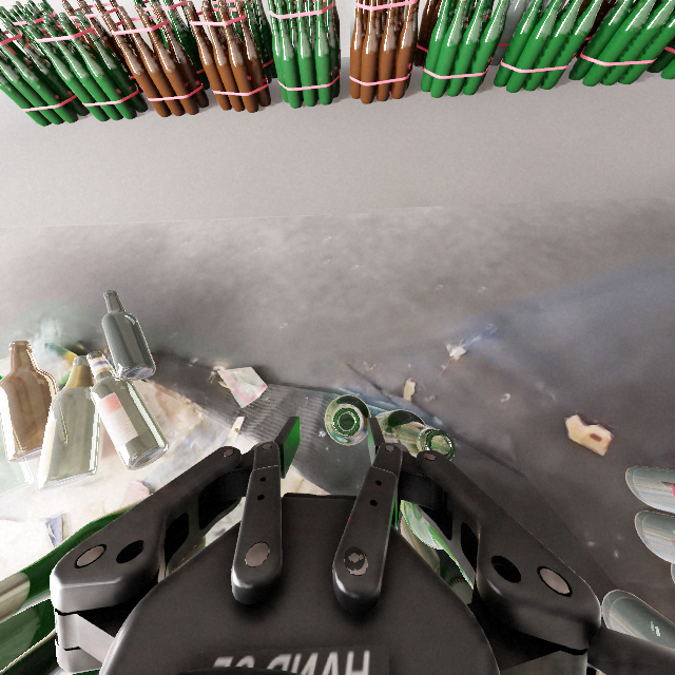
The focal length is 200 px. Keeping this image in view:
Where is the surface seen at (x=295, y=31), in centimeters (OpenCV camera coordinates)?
(-16.7, -122.7, 78.5)

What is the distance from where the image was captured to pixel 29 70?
860 millimetres

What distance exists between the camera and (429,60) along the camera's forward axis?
33.03 inches

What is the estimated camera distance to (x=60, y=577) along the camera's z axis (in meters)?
0.051

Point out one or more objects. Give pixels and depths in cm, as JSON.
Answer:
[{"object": "green glass bottle", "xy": [352, 410], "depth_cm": 18.9}]

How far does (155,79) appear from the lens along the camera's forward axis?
0.859 metres

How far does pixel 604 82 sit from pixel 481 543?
1801 mm

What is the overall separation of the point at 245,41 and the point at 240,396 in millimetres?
1383

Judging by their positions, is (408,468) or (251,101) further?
(251,101)

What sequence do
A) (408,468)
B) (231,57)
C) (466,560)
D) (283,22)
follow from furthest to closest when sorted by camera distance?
1. (231,57)
2. (283,22)
3. (408,468)
4. (466,560)

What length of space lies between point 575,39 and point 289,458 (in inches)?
65.44

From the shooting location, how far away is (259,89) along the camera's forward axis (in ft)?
2.926

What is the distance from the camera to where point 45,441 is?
1.223 feet

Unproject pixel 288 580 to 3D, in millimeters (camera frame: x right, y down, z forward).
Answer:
(-13, 63, 51)

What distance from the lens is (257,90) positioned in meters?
0.890

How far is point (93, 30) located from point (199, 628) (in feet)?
6.178

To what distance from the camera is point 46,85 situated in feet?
2.971

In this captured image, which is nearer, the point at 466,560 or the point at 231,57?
the point at 466,560
